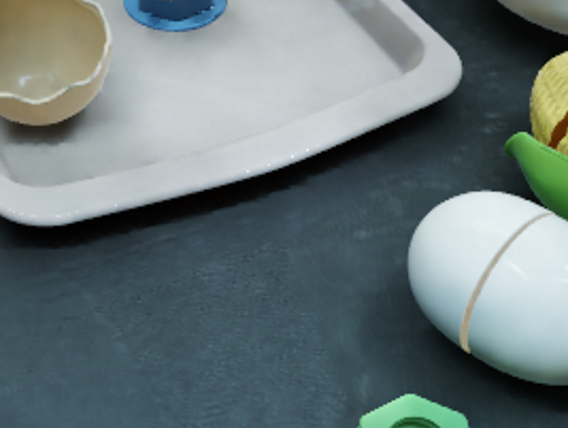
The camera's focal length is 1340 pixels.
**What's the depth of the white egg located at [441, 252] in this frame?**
12.3 in

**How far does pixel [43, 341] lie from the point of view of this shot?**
13.1 in

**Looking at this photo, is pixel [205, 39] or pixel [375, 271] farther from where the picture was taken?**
pixel [205, 39]

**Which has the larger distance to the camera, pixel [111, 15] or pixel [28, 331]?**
pixel [111, 15]

